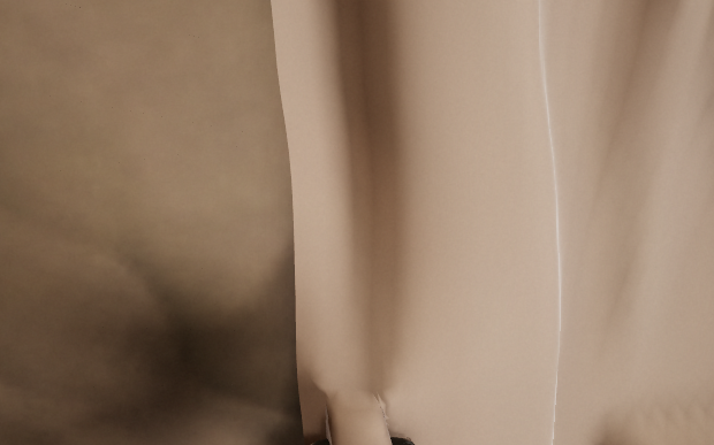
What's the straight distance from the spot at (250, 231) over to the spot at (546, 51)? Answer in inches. approx 2.1 inches
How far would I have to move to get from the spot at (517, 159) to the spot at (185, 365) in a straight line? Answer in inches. Somewhere around 2.8 inches.
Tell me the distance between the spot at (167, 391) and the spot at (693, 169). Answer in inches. ~4.0 inches
